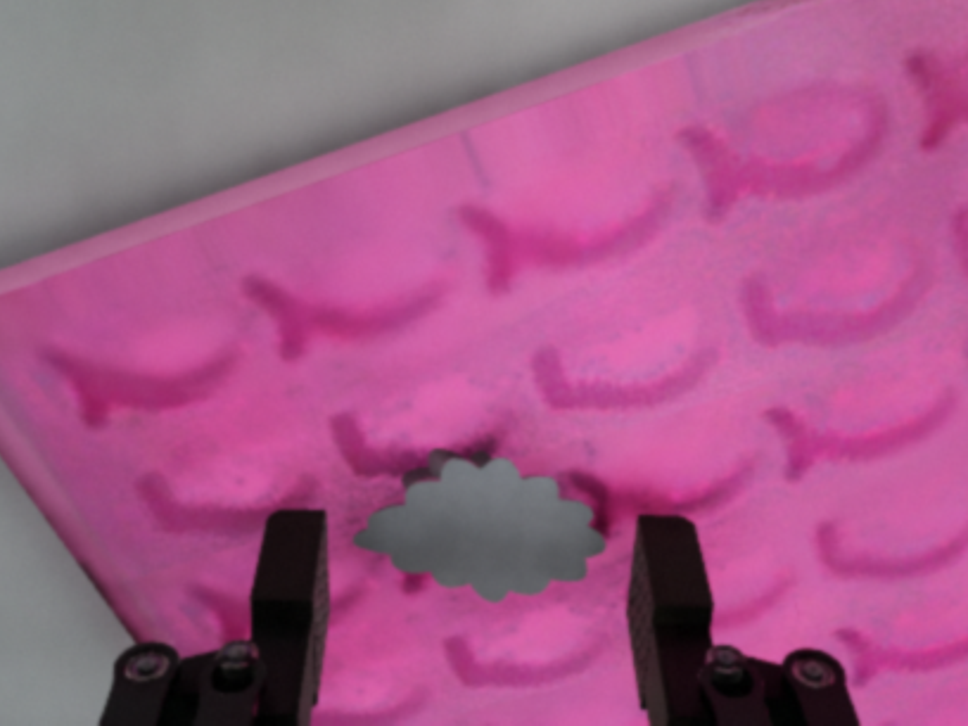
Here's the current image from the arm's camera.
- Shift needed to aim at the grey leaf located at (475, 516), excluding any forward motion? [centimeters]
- 0.1 cm left and 0.3 cm up.
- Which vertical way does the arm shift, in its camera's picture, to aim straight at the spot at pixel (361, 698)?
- Down.
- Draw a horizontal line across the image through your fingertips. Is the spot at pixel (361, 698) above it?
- No.
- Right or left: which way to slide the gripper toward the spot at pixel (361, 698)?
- Left.
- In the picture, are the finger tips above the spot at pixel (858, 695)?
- Yes.
